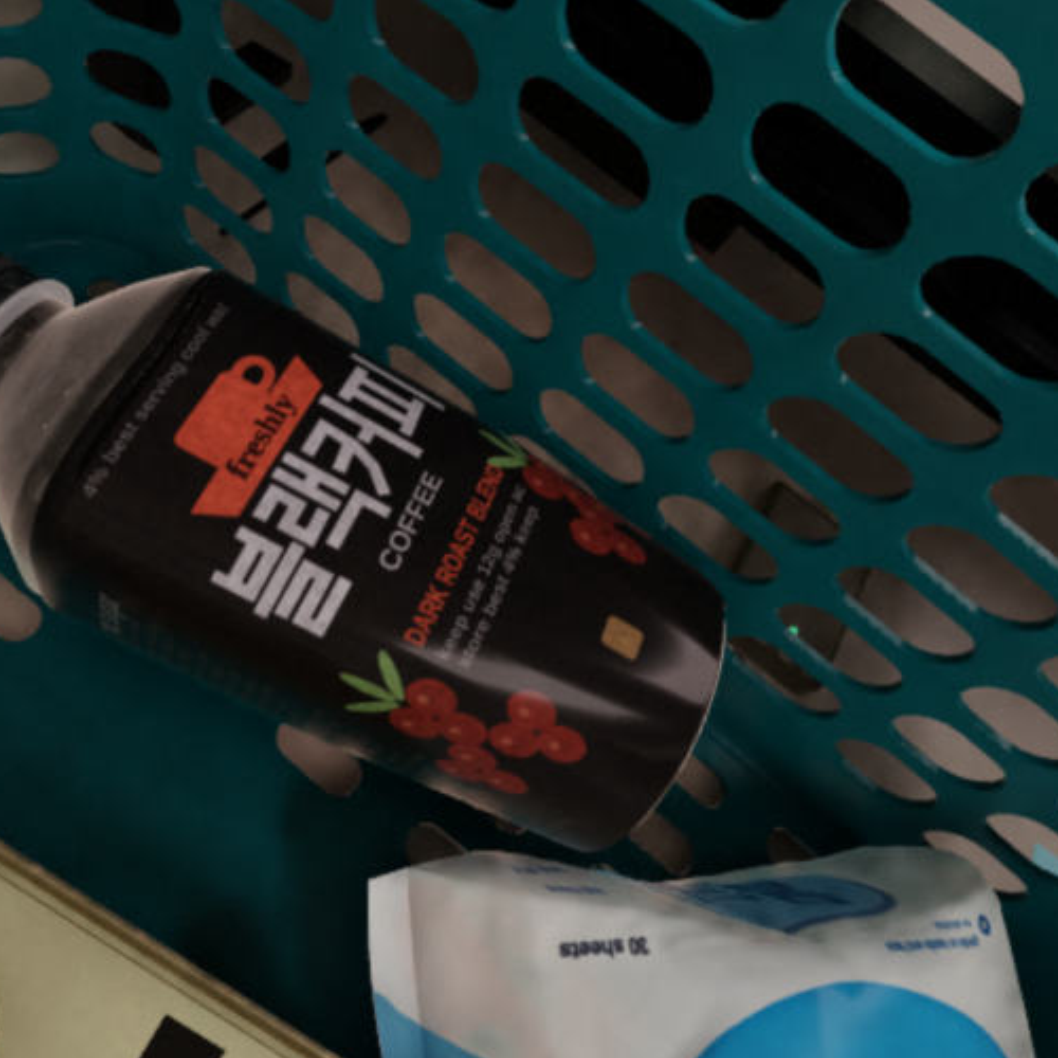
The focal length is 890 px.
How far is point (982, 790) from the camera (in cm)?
18.8
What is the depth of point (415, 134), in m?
0.288
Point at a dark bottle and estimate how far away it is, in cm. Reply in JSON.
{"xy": [219, 409], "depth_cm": 14.8}
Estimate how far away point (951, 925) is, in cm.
16.5
